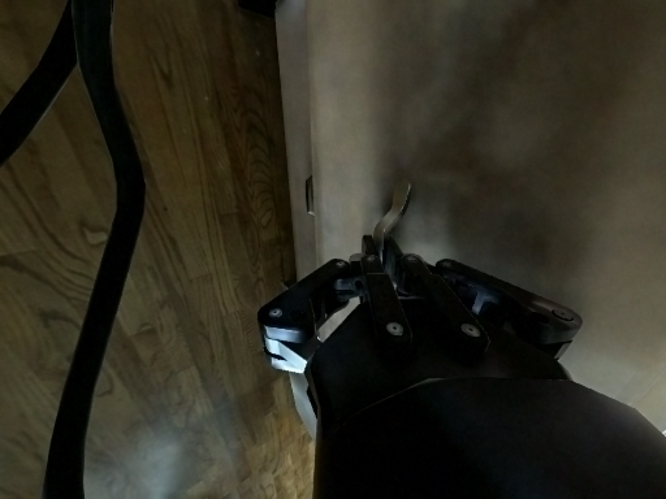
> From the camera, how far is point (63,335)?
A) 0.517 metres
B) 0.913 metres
A) 0.517 metres
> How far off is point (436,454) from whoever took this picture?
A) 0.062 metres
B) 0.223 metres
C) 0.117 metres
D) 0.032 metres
D) 0.032 metres
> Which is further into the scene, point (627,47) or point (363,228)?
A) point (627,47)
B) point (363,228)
B) point (363,228)
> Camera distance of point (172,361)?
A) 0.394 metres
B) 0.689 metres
B) 0.689 metres
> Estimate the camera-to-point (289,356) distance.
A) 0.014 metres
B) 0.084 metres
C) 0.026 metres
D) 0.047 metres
B) 0.084 metres
